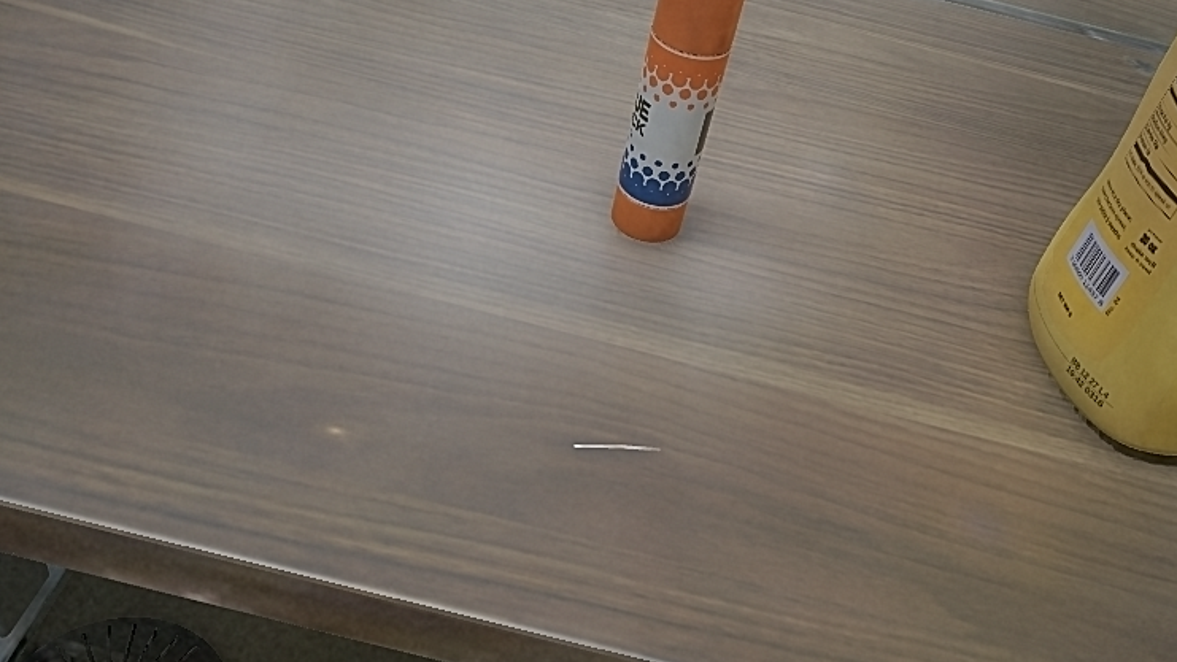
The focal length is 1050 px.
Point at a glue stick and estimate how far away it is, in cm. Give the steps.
Position in the image: (682, 78)
Edge pixels: (629, 128), (703, 148)
Span in the image = sqrt((703 - 629)^2 + (148 - 128)^2) = 77 px
Physical span ≈ 2.7 cm
Depth = focal length * physical span / span in the image = 1050 * 2.7 / 77 = 36.8 cm
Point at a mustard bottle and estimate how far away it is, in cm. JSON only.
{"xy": [1128, 292], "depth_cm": 34.1}
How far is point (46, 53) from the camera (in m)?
0.404
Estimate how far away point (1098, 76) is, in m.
0.581
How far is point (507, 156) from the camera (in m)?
0.414
